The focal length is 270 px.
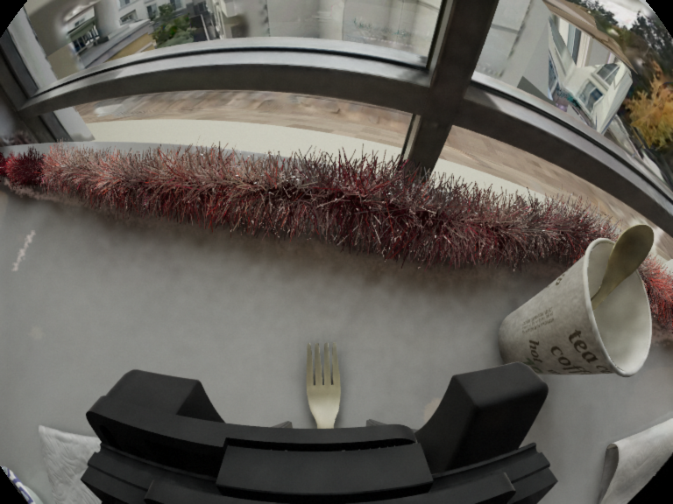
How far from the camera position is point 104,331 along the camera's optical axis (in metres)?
0.187

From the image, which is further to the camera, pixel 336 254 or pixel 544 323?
pixel 336 254

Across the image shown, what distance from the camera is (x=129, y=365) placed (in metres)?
0.176

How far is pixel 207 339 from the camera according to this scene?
194 mm

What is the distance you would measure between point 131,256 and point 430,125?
1.258 feet

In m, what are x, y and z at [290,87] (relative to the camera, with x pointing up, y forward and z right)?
(0.218, 0.315, -0.061)

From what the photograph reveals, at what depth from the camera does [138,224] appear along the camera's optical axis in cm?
23.9

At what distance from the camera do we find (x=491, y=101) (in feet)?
0.897

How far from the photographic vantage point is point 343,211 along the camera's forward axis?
219mm

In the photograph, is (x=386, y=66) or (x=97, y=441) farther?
(x=386, y=66)

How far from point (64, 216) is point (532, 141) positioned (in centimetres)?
64.3

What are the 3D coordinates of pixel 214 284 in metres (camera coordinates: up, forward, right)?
(-0.028, 0.215, -0.103)

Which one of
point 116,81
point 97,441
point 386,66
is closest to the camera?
point 97,441

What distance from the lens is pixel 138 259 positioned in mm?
222

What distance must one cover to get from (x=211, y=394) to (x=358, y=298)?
14.0cm

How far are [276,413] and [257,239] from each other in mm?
146

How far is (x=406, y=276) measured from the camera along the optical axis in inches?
8.92
